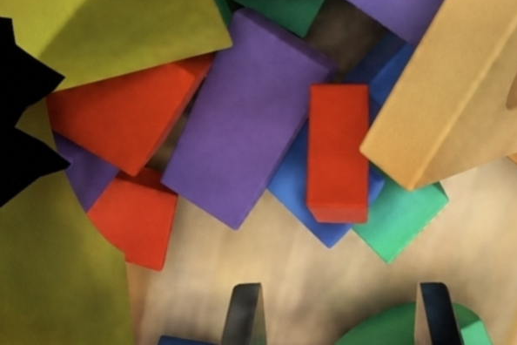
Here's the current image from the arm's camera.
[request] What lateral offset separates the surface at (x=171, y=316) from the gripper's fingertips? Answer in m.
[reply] left by 0.077 m
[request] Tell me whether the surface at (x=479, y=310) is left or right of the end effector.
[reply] right
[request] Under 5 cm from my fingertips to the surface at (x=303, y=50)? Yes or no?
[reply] no
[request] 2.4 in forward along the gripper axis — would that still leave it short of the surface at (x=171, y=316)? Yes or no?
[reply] yes
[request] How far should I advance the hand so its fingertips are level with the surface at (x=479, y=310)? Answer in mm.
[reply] 108 mm
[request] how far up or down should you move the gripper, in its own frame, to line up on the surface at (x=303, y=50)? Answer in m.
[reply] up by 0.042 m
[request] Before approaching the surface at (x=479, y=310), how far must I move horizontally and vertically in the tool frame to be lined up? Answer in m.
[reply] right by 0.067 m / down by 0.098 m
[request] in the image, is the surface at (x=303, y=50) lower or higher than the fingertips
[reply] higher
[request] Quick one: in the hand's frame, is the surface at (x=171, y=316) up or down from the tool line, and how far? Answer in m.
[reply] down by 0.097 m
